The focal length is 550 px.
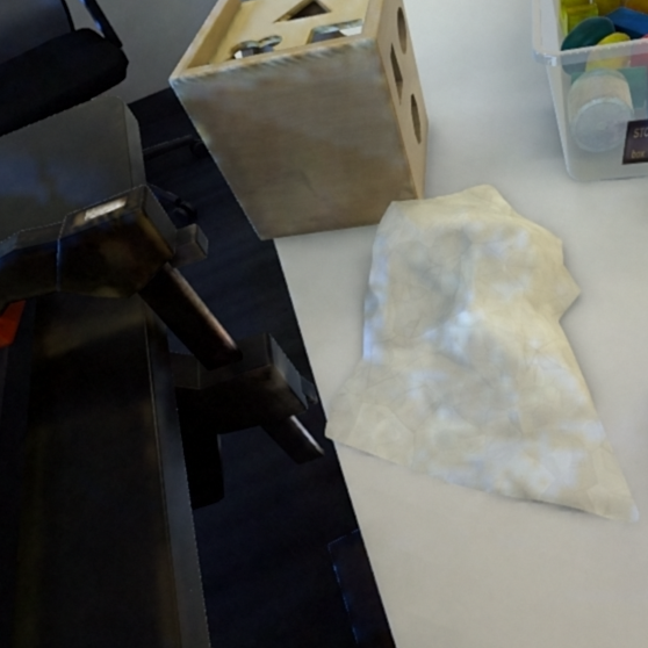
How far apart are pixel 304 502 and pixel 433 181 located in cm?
85.2

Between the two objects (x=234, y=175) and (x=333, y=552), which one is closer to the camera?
(x=234, y=175)

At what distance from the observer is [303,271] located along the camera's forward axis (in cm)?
43.3

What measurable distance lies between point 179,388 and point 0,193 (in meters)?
0.159

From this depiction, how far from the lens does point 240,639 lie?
1.020 m

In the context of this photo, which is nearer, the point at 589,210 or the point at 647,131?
the point at 647,131

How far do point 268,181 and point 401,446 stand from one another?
227 millimetres

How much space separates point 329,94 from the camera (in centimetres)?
35.7

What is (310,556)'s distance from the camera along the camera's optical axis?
106.5 centimetres

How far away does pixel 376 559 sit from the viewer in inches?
10.92

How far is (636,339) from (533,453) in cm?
9.6

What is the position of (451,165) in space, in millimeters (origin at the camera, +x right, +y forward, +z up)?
(112, 455, 137)

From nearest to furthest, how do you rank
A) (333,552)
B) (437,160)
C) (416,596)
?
(416,596) → (437,160) → (333,552)

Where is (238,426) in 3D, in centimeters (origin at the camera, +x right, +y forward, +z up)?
(-3.7, 26.7, -4.8)

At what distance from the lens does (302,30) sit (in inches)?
15.40

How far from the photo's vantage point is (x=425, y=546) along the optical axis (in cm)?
27.2

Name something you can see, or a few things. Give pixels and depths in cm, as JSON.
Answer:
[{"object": "wooden shape sorter cube", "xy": [325, 106], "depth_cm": 36.4}, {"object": "crumpled cloth", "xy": [455, 338], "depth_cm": 31.7}]

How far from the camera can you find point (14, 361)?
0.209 meters
